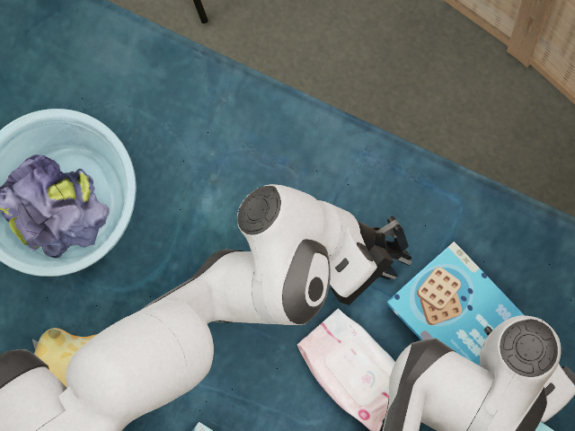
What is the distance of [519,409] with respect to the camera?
4.724 ft

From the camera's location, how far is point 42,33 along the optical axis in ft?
6.494

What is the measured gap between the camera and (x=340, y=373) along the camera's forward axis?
1.802m

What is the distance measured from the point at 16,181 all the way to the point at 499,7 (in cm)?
117.5

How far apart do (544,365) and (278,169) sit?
0.627 meters

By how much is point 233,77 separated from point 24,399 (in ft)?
2.535

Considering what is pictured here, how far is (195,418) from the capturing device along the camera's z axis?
1841mm

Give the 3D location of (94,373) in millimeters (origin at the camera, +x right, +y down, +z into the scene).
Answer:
(-208, 170, 1309)

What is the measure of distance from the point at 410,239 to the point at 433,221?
46mm

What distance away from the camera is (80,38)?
6.471 ft

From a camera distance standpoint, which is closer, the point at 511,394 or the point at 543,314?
the point at 511,394

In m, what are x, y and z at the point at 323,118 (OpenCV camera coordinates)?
(0.057, -0.152, 1.913)

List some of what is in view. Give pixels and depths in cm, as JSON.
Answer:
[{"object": "purple clothing", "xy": [38, 194], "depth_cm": 181.2}]

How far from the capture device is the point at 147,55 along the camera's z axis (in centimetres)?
195.7

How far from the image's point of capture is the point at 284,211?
1544 mm

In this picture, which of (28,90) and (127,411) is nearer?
(127,411)

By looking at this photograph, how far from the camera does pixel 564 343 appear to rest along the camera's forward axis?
1.817m

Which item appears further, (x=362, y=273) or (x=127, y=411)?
(x=362, y=273)
